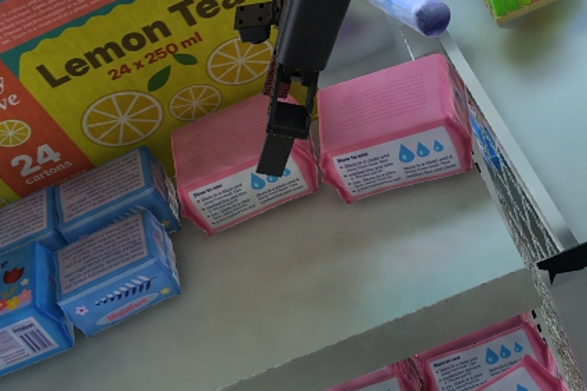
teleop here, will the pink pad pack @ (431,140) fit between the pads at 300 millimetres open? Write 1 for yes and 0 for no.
1
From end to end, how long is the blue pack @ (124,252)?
135 millimetres
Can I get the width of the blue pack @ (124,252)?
95 millimetres
